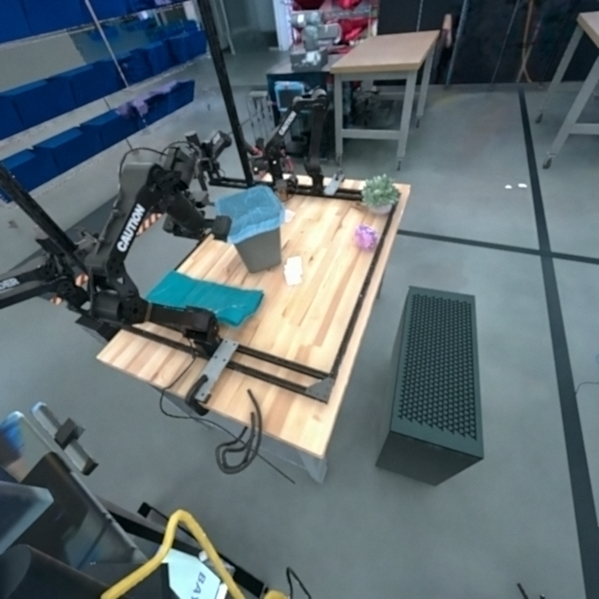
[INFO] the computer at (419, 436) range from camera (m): 0.817
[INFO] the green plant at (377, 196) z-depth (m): 1.130
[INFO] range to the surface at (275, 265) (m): 1.061
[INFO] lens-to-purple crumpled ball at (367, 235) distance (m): 1.020
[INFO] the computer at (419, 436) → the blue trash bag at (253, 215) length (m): 0.817
